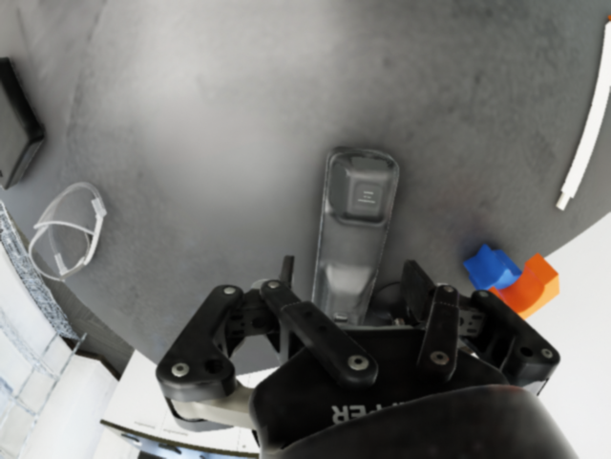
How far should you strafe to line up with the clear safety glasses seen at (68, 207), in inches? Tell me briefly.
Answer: That's 8.7 inches to the left.
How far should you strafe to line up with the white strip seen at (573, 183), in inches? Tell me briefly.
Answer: That's 8.6 inches to the right.
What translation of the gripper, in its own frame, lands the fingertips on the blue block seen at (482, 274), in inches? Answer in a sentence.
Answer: The gripper should go 4.6 inches to the right, 0.8 inches down and 0.7 inches forward.
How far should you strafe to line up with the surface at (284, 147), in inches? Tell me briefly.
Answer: That's 1.6 inches to the left.
